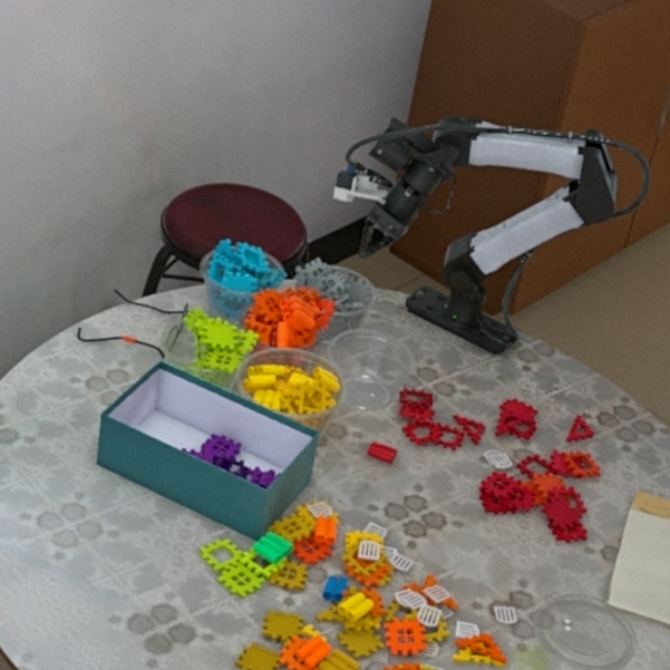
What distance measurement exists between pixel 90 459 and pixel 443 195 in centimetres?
190.1

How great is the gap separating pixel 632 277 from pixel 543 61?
34.41 inches

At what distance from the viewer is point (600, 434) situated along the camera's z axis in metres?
2.86

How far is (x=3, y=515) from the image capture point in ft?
8.18

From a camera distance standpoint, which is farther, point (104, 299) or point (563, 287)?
point (563, 287)

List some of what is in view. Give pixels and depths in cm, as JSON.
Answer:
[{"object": "teal box", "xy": [148, 409], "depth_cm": 270.9}, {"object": "green toy block", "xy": [279, 546], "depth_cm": 248.7}]

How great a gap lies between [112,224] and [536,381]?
116.5 centimetres

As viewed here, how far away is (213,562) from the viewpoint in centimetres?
247.3

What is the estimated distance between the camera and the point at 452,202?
432.1 centimetres

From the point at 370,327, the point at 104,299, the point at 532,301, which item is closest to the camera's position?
the point at 370,327

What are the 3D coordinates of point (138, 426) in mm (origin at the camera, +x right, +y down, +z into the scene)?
(-302, 141, 2694)

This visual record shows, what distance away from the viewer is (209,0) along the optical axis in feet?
11.77

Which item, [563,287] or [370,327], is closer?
[370,327]

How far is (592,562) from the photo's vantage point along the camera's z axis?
2.61 meters

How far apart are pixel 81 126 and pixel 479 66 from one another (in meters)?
1.06

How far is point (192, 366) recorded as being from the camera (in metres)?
2.77

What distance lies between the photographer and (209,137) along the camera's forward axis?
3.82 m

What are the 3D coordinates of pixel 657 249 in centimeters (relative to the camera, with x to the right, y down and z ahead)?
(87.2, -23.3, 477.1)
